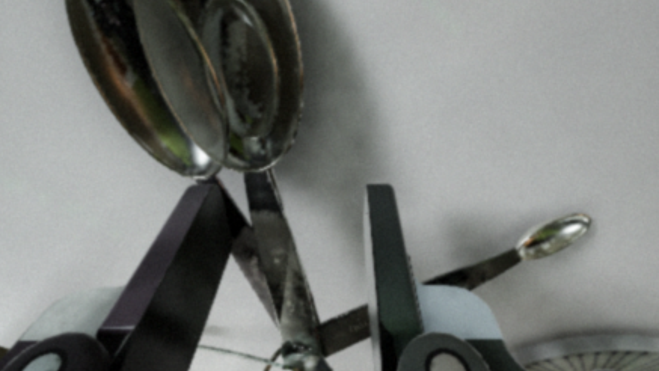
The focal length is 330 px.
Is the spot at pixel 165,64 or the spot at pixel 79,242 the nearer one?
the spot at pixel 165,64

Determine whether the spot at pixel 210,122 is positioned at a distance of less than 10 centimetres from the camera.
yes

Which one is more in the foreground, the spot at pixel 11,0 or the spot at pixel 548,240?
the spot at pixel 11,0

